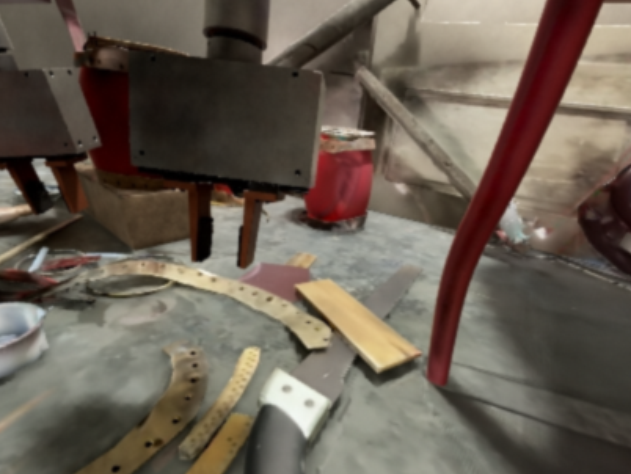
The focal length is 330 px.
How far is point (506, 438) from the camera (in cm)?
33.1
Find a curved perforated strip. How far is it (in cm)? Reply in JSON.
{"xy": [162, 413], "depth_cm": 30.6}
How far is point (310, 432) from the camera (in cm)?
28.7
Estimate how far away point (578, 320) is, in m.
0.556
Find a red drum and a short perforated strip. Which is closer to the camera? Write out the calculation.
Red drum: pixel (349, 184), depth ≈ 76.3 cm
Short perforated strip: pixel (244, 364), depth ≈ 37.7 cm
Comparison: 37.7 < 76.3
Answer: short perforated strip
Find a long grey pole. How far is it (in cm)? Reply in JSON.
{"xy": [368, 7], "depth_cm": 79.6}
